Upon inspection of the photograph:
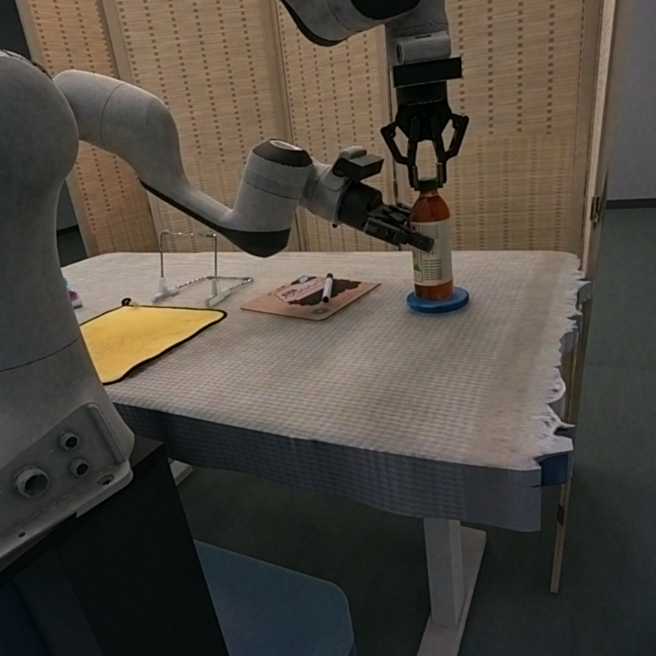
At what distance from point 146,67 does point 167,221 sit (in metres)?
0.453

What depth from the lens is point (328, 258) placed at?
1217 millimetres

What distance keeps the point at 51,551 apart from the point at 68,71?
680 millimetres

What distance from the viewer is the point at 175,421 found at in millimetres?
653

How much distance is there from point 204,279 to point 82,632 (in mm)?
784

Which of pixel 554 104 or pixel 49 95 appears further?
pixel 554 104

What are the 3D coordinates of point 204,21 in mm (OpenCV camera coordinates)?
(-367, -911, 1504)

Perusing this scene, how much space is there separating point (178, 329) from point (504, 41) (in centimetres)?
99.8

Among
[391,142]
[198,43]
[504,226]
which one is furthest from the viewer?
[198,43]

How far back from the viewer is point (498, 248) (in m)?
1.345

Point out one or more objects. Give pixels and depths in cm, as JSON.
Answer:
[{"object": "blue round disc", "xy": [429, 306], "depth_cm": 80.8}, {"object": "yellow towel", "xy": [128, 333], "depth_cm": 91.5}, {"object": "tea bottle", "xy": [429, 204], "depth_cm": 76.8}, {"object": "silver wire stand", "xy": [218, 294], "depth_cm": 102.1}]

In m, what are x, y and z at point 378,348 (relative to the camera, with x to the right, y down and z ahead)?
(0.073, 0.029, 0.728)

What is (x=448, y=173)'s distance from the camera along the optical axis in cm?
131.9

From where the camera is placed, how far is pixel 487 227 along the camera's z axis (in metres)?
1.335

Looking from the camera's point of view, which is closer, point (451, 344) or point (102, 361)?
point (451, 344)

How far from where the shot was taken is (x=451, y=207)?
53.08 inches

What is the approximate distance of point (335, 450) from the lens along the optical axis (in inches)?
21.48

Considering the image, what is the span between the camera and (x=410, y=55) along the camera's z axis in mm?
642
